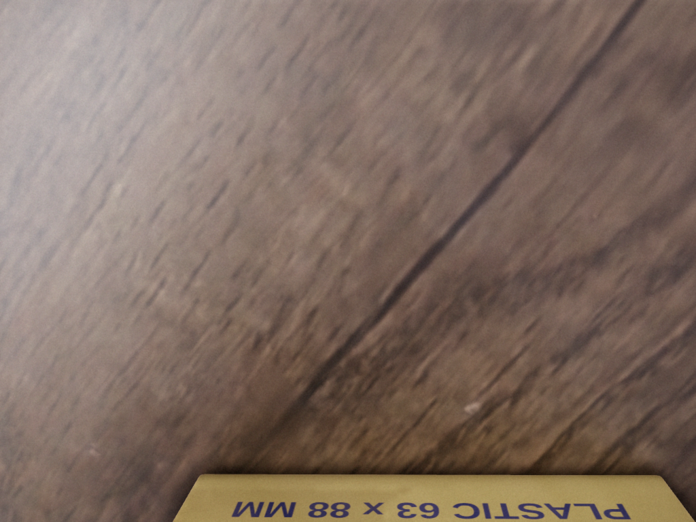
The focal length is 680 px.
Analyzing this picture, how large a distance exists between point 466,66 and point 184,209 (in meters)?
0.042

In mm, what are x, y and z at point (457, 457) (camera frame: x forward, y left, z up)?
(96, -15, -28)

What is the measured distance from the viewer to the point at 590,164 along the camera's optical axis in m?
0.087

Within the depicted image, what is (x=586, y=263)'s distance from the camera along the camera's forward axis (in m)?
0.089

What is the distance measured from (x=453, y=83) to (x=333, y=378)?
43 millimetres

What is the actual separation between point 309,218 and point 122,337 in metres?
0.032

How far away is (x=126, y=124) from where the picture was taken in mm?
91

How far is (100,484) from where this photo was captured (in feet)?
0.332

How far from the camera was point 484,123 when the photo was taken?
0.087m

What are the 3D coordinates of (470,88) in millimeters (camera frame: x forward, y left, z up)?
(86, -16, 22)

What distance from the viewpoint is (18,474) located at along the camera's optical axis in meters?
0.102

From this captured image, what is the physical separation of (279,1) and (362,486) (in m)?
0.065

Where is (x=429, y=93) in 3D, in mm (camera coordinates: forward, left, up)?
(87, -10, 21)

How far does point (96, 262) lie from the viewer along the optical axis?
3.73 inches

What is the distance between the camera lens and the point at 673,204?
3.43 inches

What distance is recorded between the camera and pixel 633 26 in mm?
84

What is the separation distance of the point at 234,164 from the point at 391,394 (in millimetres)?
38

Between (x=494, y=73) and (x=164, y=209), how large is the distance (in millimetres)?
47
